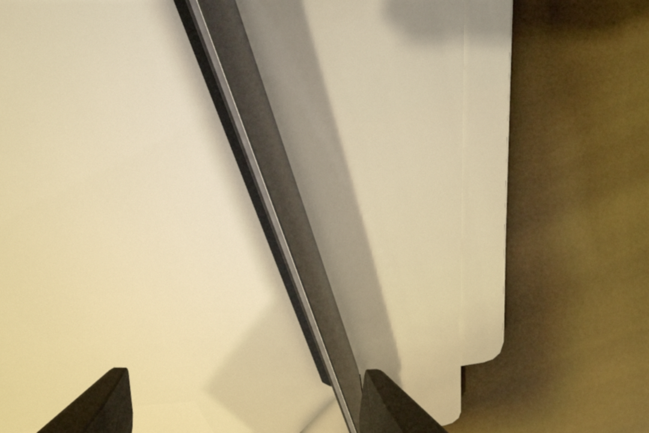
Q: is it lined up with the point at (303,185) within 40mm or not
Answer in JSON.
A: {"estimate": false}
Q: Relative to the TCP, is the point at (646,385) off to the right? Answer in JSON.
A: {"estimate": true}
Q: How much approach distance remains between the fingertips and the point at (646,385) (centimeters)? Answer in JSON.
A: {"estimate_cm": 23.7}
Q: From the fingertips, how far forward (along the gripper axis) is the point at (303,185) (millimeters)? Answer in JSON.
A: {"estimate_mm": 207}
